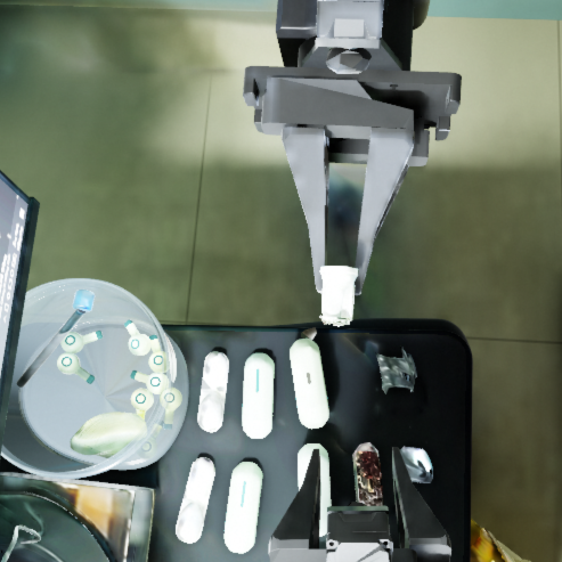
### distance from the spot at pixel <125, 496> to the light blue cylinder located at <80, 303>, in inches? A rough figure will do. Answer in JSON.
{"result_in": 5}

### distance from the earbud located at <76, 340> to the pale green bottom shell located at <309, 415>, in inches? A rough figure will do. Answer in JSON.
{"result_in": 7}

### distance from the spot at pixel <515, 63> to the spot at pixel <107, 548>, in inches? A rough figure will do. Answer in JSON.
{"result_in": 28}

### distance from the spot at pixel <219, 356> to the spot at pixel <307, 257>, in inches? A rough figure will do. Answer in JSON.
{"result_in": 13}

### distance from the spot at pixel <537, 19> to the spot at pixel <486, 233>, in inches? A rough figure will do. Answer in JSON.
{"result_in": 11}

